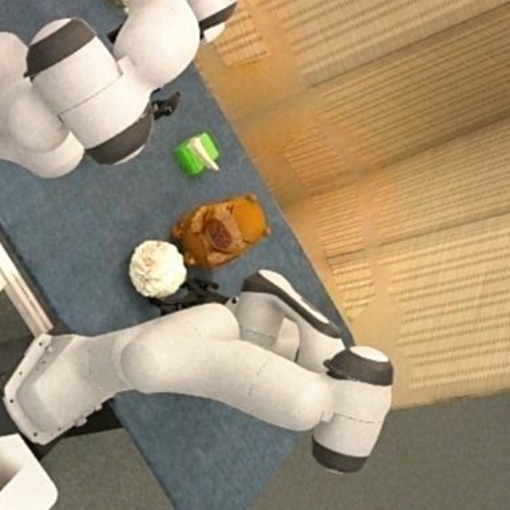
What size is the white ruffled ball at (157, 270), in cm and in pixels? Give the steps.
Actual size ≈ 11.4 cm
Edges: (157, 240), (157, 296)
Size in pixels = 296 − 240 = 56 px
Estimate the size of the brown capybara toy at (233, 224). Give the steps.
Actual size ≈ 19.2 cm
Edges: (183, 247), (262, 212)
Size in pixels = √((262 − 183)² + (247 − 212)²) = 86 px
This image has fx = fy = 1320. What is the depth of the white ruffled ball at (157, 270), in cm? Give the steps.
Distance from the camera = focal length × actual size ÷ size in pixels = 1320 × 11.4 ÷ 56 = 268.7 cm
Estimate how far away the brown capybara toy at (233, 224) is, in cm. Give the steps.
Distance from the camera = focal length × actual size ÷ size in pixels = 1320 × 19.2 ÷ 86 = 294.7 cm
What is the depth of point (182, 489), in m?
2.721
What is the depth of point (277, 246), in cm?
308.1
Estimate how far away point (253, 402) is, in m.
2.185
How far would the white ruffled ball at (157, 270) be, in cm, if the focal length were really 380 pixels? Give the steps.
Distance from the camera = focal length × actual size ÷ size in pixels = 380 × 11.4 ÷ 56 = 77.4 cm
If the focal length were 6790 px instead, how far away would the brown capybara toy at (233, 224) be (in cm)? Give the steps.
Distance from the camera = focal length × actual size ÷ size in pixels = 6790 × 19.2 ÷ 86 = 1515.9 cm
